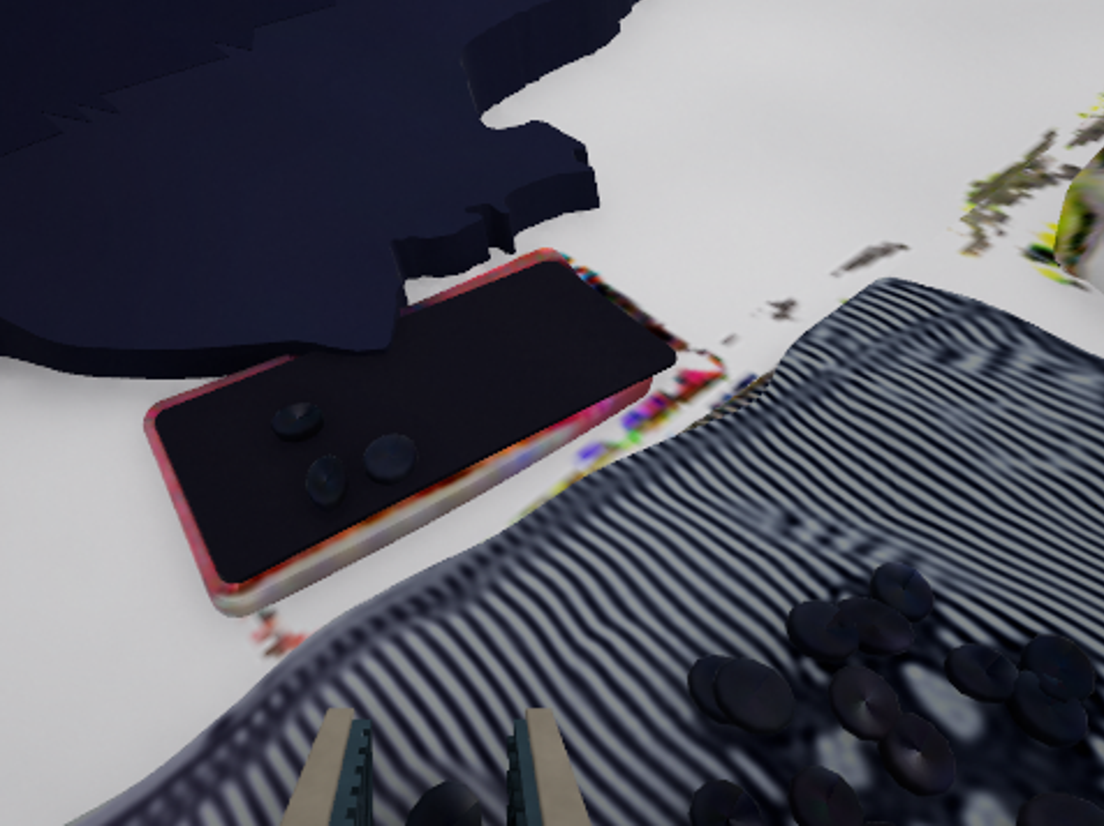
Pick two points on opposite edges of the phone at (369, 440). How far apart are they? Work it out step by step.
Actual size ~ 15.2 cm
Endpoints: (178, 518), (647, 329)
Size in the image = sqrt((647 - 178)**2 + (518 - 329)**2) = 506 px
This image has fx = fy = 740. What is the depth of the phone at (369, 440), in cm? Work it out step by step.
Depth = focal length * actual size / size in the image = 740 * 15.2 / 506 = 22.2 cm
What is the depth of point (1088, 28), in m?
0.441
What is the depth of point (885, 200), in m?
0.314
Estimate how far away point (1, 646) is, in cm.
17.9
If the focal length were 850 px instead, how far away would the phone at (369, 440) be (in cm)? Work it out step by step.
Depth = focal length * actual size / size in the image = 850 * 15.2 / 506 = 25.5 cm
